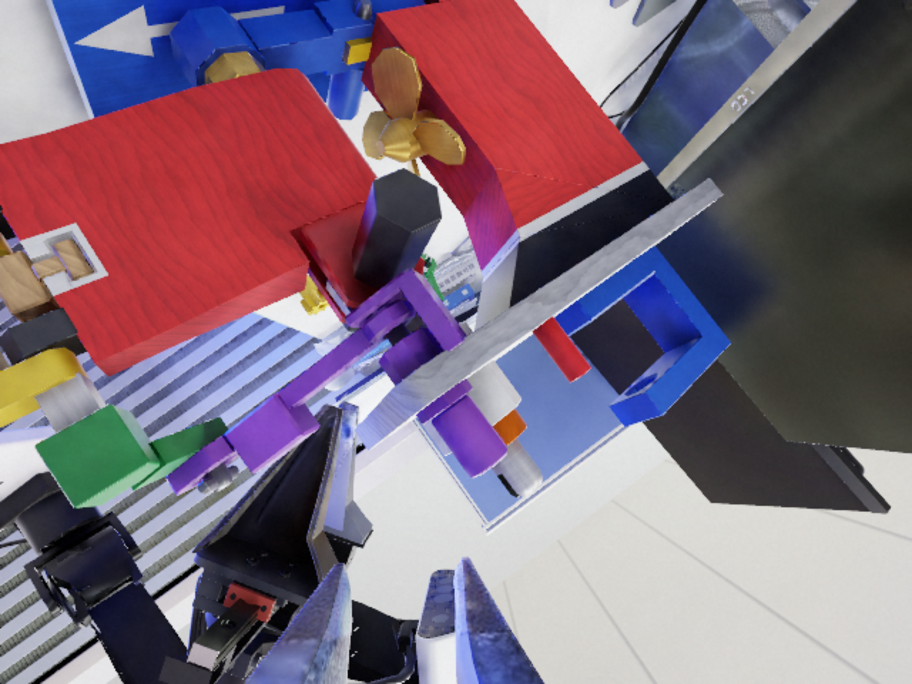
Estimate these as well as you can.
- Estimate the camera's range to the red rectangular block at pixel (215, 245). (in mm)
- ~162 mm
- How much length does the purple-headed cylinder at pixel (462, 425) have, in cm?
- ~2 cm
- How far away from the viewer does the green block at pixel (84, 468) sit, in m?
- ~0.13 m
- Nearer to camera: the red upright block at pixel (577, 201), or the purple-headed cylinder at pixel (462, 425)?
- The purple-headed cylinder
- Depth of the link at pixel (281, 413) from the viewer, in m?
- ~0.16 m
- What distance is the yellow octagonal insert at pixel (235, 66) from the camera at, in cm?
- ~19 cm
